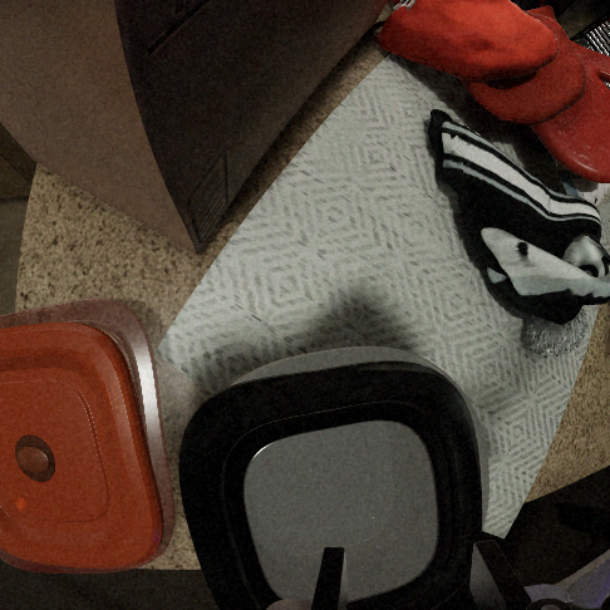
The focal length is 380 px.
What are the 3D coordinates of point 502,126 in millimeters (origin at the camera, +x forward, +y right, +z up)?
(337, 209, 199)

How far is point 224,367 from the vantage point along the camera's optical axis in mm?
261

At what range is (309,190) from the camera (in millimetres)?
286

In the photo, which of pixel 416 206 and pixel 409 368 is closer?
pixel 409 368

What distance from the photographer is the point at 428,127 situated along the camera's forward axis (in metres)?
0.306

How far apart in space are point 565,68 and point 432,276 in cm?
24.2

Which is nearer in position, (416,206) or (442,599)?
(442,599)

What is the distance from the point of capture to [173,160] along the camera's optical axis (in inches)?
5.29

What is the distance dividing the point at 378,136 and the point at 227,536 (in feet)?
1.041

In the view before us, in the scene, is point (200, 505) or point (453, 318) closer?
point (200, 505)

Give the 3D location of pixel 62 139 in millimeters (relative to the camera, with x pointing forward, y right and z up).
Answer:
(154, -129, 82)

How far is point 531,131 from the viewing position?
32.3 centimetres

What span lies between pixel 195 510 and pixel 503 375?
278 mm

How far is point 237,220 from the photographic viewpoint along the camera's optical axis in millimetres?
275

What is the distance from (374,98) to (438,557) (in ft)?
1.218

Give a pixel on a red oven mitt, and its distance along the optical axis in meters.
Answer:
[436,25], 0.269 meters

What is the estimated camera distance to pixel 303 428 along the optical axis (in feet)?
0.591

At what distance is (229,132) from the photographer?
0.174 meters
